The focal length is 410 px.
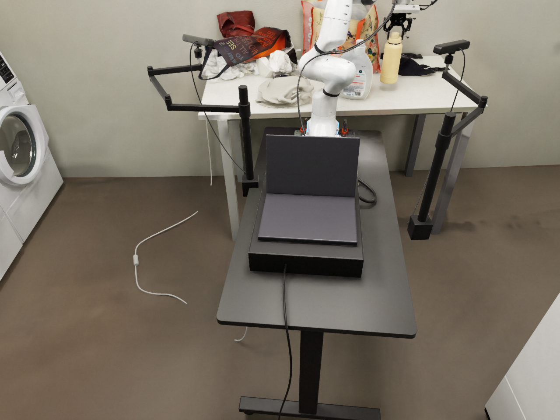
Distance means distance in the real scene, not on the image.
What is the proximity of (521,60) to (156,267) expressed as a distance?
2777 millimetres

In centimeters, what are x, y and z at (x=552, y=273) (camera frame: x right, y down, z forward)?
(164.7, 38.4, 247.5)

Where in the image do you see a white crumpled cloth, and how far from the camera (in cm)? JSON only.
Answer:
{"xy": [284, 63], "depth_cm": 238.5}

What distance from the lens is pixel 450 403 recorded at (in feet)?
6.21

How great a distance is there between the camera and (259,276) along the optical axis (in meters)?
1.38

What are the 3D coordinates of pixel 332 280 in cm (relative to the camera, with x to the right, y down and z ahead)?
(17.3, 23.4, 135.5)

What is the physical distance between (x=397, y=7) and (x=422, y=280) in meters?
1.50

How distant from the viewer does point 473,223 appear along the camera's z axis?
9.288 ft

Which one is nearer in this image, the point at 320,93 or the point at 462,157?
the point at 320,93

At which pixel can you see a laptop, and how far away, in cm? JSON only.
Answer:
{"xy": [301, 176], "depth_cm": 150.1}

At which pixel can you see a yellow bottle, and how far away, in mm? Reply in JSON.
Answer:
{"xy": [388, 64], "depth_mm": 2196}

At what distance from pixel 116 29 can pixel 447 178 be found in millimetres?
2259

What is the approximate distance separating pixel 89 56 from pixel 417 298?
2.57 m

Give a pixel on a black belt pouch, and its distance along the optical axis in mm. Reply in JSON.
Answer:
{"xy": [406, 63], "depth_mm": 2472}

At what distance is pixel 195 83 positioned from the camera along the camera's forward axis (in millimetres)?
2822

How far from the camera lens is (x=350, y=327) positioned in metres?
1.22

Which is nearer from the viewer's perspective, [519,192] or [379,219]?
[379,219]

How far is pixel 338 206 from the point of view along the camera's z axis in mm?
1479

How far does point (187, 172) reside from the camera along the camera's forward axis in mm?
3302

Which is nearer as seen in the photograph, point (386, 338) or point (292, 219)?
point (292, 219)

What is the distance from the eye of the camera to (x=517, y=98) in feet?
9.68

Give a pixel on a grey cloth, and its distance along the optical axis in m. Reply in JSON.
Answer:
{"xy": [276, 92], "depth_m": 2.167}
